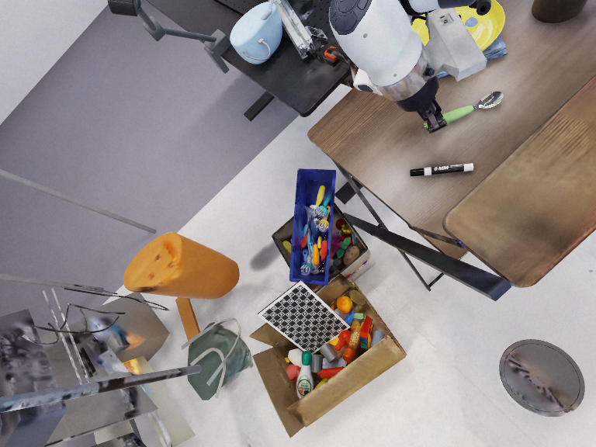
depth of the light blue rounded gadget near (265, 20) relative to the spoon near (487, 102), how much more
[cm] Around 13.5 centimeters.
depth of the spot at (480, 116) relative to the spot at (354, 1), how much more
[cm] Around 24.7 centimeters.
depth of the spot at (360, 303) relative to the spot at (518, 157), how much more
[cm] Around 66.4 centimeters.
